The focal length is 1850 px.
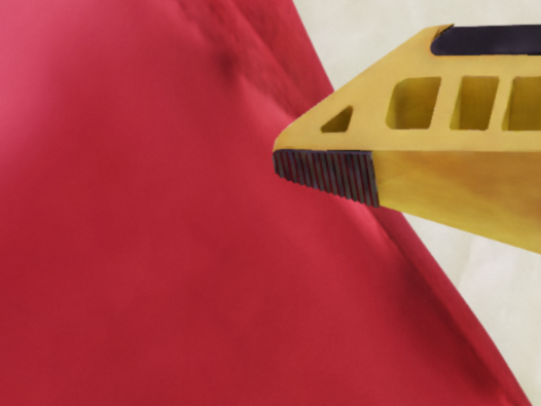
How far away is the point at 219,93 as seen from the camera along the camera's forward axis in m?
0.41

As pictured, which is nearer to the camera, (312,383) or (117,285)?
(117,285)

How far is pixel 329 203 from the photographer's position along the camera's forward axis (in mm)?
421

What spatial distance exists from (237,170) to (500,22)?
172 mm

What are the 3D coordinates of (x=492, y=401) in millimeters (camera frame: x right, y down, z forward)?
(53, 48, 445)

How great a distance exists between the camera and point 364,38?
50.9cm

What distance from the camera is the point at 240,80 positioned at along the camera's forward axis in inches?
16.28

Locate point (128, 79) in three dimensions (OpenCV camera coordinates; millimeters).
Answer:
(-30, -26, 390)

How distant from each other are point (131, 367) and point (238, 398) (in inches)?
1.08

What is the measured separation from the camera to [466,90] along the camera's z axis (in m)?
0.34

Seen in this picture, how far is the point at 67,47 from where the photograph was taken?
1.257ft

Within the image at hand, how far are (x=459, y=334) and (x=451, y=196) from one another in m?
0.10

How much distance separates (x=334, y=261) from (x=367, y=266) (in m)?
0.01

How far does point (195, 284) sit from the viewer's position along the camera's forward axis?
386 millimetres

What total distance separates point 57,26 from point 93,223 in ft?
0.14

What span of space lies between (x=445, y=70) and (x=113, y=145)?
80mm

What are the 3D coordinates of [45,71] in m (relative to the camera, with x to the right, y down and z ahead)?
(-0.046, -0.027, 0.378)

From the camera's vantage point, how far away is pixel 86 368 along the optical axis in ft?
1.20

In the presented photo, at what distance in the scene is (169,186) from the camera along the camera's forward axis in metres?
0.39
